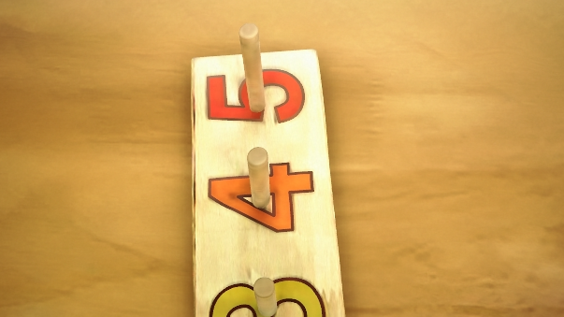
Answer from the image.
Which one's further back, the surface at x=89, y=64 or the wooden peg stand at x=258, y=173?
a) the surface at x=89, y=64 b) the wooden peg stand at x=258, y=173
a) the surface at x=89, y=64
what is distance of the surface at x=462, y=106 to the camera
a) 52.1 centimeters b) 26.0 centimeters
b) 26.0 centimeters
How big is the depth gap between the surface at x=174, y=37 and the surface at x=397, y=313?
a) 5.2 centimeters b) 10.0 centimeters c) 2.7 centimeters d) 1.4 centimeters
a) 5.2 centimeters
